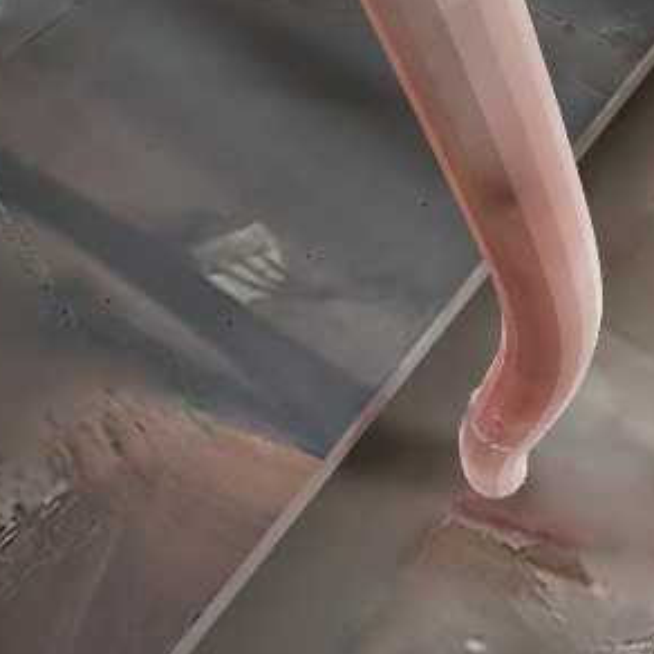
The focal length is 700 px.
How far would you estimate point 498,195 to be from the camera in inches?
3.26

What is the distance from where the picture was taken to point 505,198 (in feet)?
0.27

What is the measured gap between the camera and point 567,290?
0.10 meters

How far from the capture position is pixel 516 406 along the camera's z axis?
0.13m

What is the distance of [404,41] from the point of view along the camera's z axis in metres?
0.07

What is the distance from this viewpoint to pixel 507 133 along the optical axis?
2.99 inches

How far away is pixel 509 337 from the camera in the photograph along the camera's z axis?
0.375ft

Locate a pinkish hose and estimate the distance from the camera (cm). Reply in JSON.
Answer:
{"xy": [453, 21], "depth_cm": 6.7}

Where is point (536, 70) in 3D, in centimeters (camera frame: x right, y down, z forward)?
(2.4, -2.9, 7.4)

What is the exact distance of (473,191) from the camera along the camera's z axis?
84 mm

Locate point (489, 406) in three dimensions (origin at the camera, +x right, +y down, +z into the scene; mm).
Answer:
(34, 16, 137)
